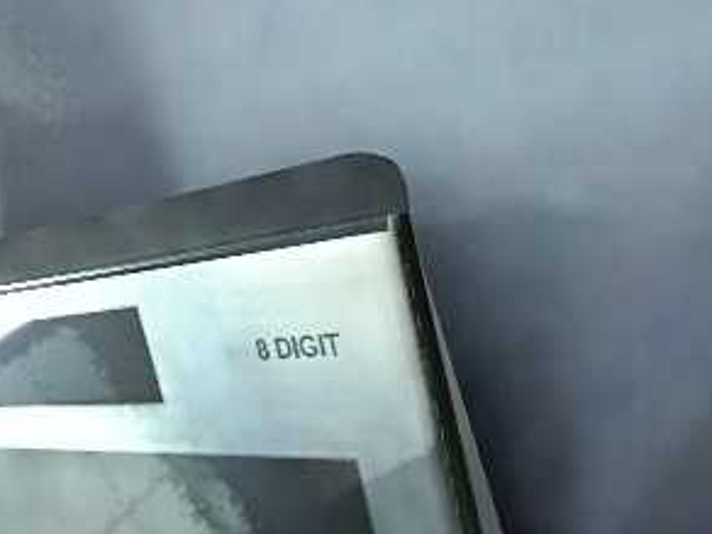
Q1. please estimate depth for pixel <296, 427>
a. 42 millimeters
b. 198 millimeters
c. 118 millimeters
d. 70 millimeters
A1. d

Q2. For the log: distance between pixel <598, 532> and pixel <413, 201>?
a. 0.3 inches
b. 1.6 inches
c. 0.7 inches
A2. b

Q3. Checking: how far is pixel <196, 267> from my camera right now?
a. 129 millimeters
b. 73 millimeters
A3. b

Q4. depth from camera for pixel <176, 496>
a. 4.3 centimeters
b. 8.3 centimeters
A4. b

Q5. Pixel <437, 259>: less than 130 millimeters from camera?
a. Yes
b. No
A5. a

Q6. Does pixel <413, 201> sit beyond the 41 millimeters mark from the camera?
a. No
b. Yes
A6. b

